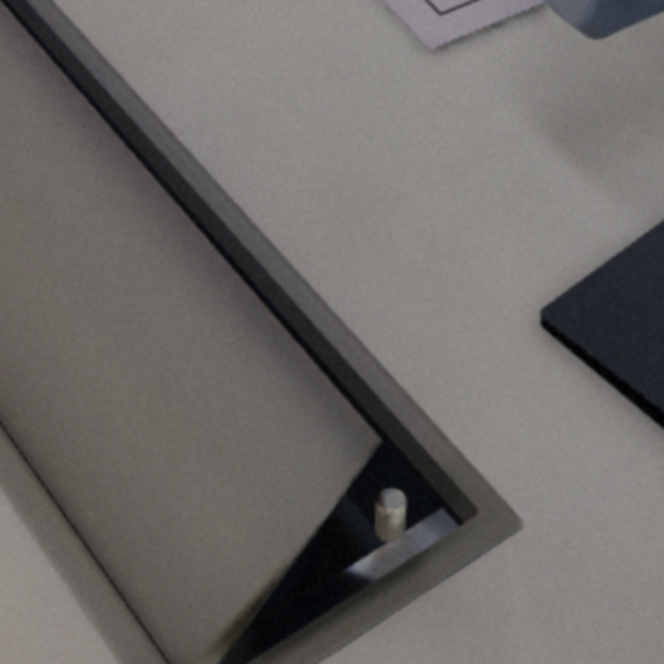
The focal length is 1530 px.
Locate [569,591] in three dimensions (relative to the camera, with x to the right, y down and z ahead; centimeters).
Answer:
(8.1, 8.8, 51.7)

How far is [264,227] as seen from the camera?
619 mm

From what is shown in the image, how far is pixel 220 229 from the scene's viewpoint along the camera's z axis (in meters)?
0.63

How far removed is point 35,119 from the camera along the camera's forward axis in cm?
58.9

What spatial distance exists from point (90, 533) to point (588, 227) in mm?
234

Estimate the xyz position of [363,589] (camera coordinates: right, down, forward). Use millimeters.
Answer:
(11, 87, 517)

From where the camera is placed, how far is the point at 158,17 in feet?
2.29

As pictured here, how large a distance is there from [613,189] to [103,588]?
0.27 metres

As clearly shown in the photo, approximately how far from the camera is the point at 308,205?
626 millimetres

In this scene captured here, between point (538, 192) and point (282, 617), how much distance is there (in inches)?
8.24

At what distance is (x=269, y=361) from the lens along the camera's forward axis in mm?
512

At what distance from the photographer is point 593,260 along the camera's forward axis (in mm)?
608

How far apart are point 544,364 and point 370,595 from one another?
0.12 m

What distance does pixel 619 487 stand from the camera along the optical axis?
543 millimetres

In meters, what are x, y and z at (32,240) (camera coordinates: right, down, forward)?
(-0.111, -0.034, 0.575)

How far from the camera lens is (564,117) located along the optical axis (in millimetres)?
657
